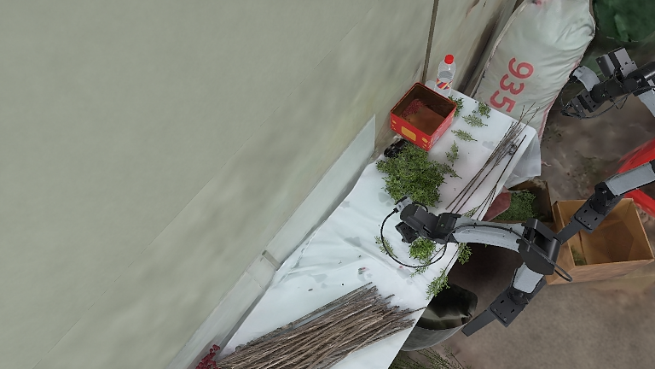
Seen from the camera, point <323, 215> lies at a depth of 1.61 m.
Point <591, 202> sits 1.50 m from the camera.
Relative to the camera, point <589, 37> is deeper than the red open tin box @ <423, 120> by 0.26 m.
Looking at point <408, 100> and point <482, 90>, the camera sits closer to point <408, 100>.
